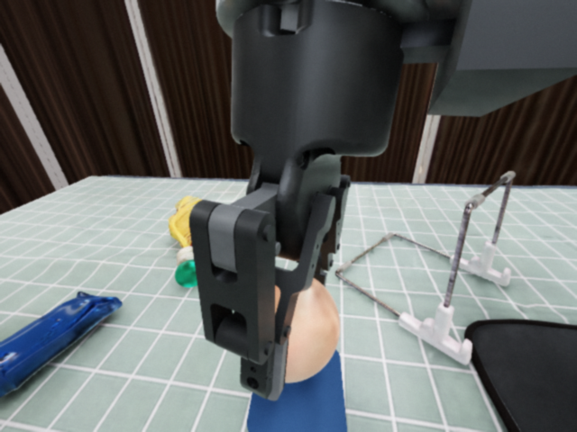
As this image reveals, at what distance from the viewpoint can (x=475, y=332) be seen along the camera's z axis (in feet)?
0.858

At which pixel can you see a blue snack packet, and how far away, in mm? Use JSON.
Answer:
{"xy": [55, 332], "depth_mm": 254}

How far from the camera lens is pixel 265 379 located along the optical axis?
0.380ft

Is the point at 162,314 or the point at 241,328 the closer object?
the point at 241,328

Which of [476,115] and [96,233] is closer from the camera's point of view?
[476,115]

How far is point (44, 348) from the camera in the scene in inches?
9.46

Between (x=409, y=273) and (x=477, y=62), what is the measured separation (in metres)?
0.332

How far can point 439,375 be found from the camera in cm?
23.0

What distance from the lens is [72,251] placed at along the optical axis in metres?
0.418

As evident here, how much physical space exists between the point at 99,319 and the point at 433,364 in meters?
0.347

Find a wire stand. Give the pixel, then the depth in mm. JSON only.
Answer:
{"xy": [441, 340], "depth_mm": 245}

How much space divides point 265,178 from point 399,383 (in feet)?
0.762

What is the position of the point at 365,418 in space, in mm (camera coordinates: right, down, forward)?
(62, 162, 204)

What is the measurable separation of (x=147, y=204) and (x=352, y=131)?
0.584 metres

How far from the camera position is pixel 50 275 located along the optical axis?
369 millimetres

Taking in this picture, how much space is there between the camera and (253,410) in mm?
159

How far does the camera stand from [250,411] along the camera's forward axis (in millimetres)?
159

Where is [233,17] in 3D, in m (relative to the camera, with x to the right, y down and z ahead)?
(-0.022, -0.080, 0.102)

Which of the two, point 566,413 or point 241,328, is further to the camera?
point 566,413
